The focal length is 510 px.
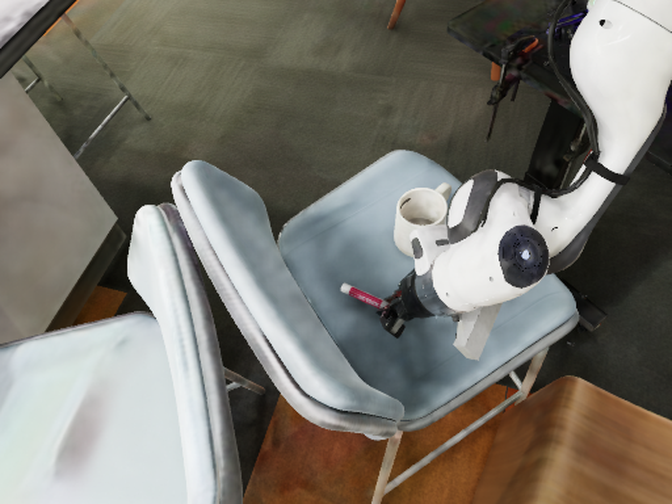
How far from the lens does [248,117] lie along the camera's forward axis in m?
2.119

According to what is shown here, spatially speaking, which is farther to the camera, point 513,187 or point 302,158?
point 302,158

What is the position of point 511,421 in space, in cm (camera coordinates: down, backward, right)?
(42.4, -126.5, 43.7)

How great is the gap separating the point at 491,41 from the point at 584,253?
0.854 metres

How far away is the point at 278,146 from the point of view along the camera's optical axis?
2.011m

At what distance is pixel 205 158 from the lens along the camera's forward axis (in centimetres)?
200.9

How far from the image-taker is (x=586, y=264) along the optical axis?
1607 millimetres

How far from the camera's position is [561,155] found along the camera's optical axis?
3.738 feet

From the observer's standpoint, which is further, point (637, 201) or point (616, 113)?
point (637, 201)

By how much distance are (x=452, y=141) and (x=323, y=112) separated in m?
0.541

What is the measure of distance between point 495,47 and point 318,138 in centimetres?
103.6

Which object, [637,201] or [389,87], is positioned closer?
[637,201]

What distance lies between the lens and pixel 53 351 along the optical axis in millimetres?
893

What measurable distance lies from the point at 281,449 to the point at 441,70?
165.5 centimetres

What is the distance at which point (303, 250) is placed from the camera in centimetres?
98.9

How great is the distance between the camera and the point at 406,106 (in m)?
2.073

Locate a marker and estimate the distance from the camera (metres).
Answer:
(348, 288), 0.898 metres

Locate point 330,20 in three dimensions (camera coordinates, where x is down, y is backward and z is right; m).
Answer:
(-1.118, -2.450, -0.029)
